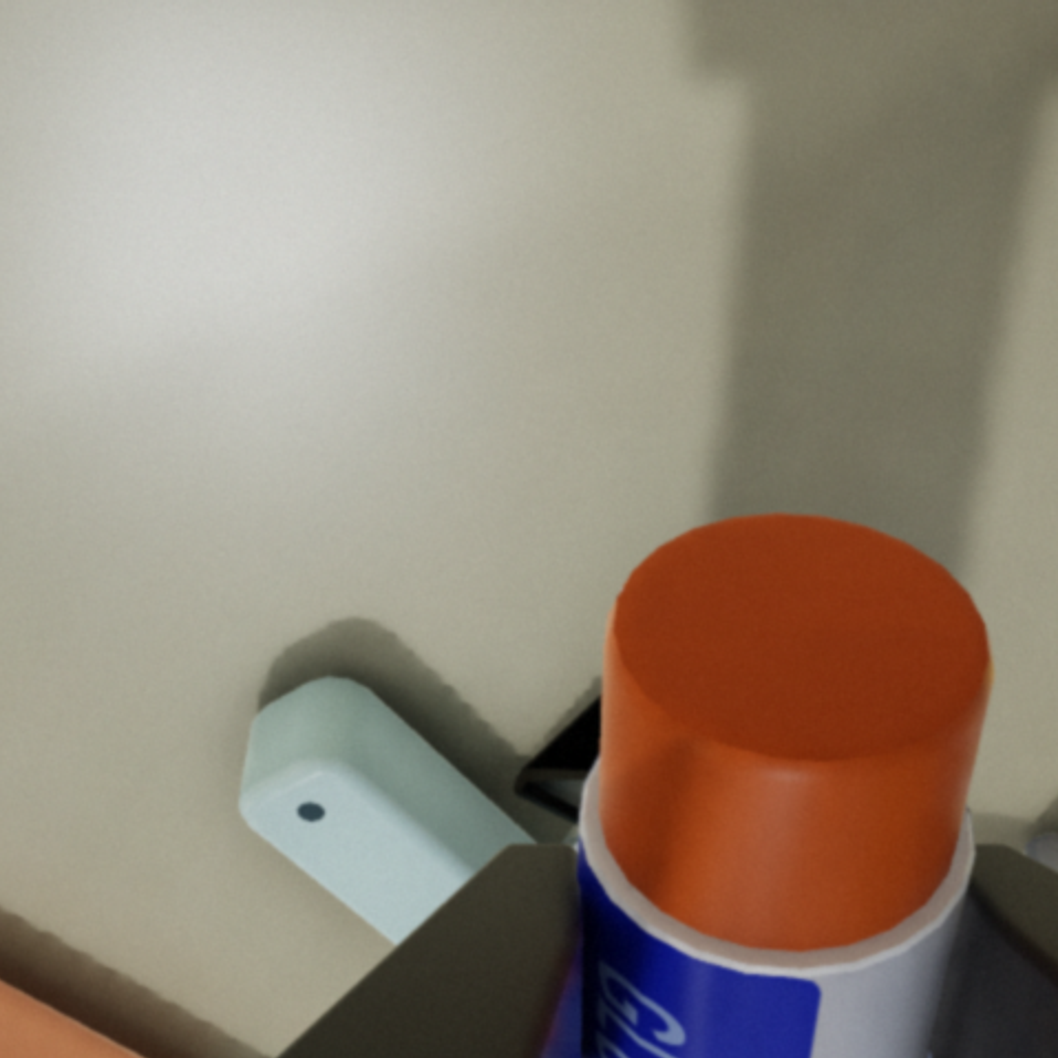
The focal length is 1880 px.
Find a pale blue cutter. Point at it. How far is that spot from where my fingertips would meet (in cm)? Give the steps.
Where the fingertips would meet: at (727, 930), depth ≈ 11.0 cm
Pale blue cutter: at (310, 763), depth ≈ 16.0 cm
Forward = object depth - fingertip depth = 16.0 - 11.0 = 5.0 cm
Right of the fingertips ≈ -3.1 cm
Down from the fingertips ≈ -0.6 cm
Total distance = sqrt(forward^2 + right^2 + down^2) = sqrt(5.0^2 + (-3.1)^2 + (-0.6)^2) = 5.9 cm
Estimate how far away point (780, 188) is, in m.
0.14
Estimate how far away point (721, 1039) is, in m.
0.09
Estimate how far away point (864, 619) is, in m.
0.09
